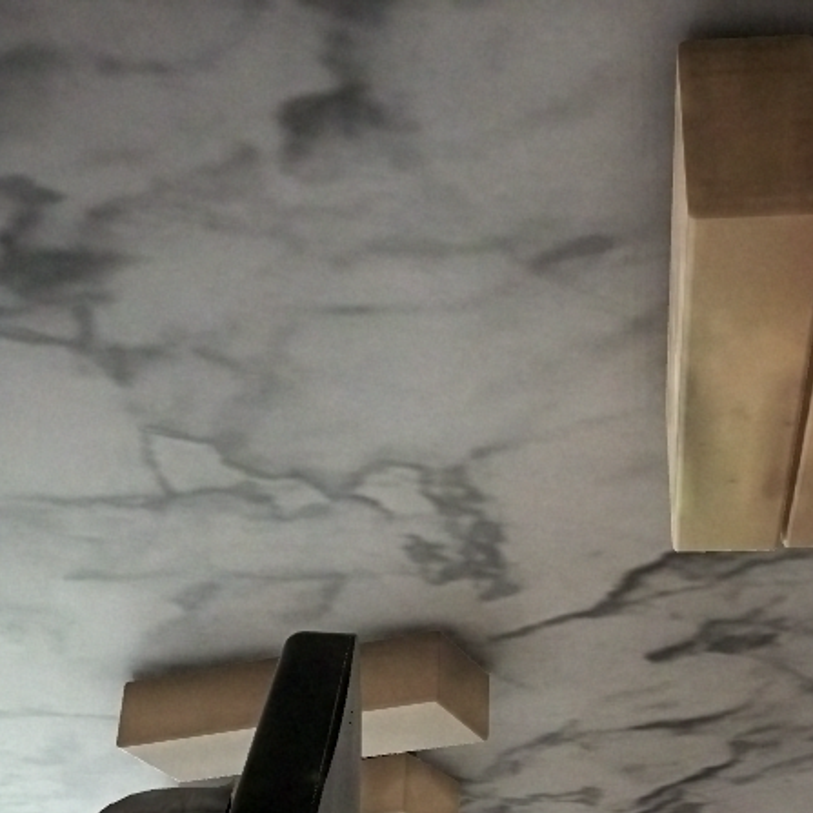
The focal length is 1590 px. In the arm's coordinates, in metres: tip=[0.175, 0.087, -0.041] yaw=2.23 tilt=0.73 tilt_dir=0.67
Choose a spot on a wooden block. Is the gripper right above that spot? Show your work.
Wooden block: pixel (732, 142)
Going straight down, the gripper lands at: (742, 389)
Error right in the image ≈ -0.005 m
Error up in the image ≈ 0.032 m
Image right, in the arm's axes = (cos(yaw), sin(yaw)) = (cos(2.23), sin(2.23)) = (-0.612, 0.790)
Image up, in the arm's axes = (-sin(yaw), cos(yaw)) = (-0.790, -0.612)
Move = error right * image right + error up * image up = -0.005 * (-0.612, 0.790) + 0.032 * (-0.790, -0.612) = (-0.022, -0.024) m
Target = tip + move = (0.175, 0.087) + (-0.022, -0.024) = (0.153, 0.063) m
Distance to move = sqrt((-0.022)^2 + (-0.024)^2) = 0.033 m
Lined up (within 0.02 m)? 0.033 >= 0.02, so no
